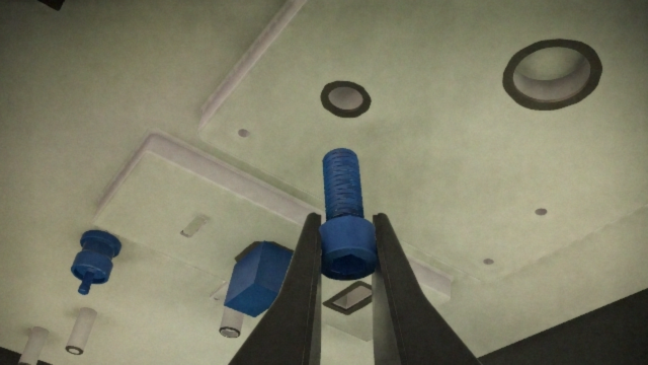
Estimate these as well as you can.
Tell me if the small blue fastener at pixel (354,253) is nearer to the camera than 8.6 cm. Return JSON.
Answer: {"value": false}
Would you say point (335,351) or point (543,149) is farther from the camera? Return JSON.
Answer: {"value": "point (335,351)"}
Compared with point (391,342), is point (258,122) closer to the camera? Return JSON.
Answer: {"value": false}
